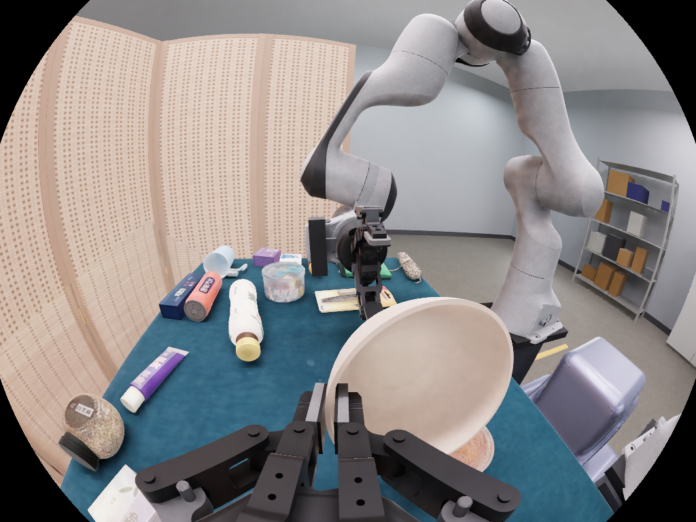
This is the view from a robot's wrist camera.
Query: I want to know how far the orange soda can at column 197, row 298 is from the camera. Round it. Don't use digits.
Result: forty-six centimetres
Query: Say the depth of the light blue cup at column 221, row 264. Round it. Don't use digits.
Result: seventy-five centimetres
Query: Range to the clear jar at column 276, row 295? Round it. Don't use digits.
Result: fifty-seven centimetres
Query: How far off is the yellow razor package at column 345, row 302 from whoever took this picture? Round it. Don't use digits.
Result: fifty-nine centimetres
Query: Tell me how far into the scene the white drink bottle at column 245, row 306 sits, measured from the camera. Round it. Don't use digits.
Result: forty-four centimetres
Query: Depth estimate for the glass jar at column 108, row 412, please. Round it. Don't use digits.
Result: seventeen centimetres
